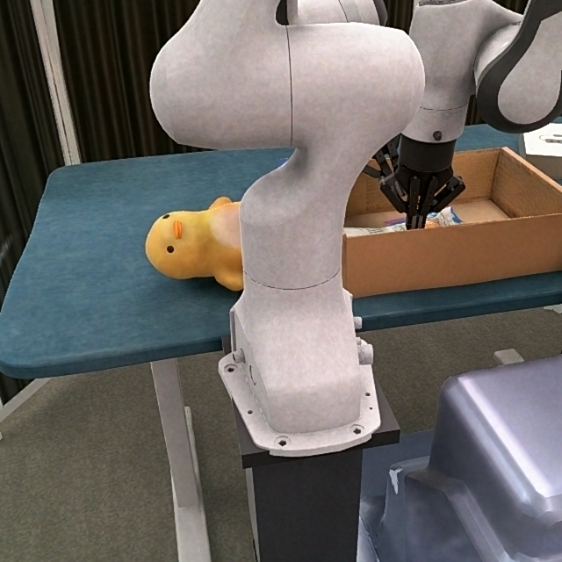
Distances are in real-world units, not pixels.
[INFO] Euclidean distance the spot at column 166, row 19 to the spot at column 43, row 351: 104.6 cm
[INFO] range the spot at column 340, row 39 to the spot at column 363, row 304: 42.8 cm
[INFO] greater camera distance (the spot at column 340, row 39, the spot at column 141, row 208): the spot at column 141, row 208
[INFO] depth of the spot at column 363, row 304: 88.1 cm
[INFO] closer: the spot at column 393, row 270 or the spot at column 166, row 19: the spot at column 393, row 270
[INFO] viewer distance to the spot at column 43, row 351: 81.3 cm
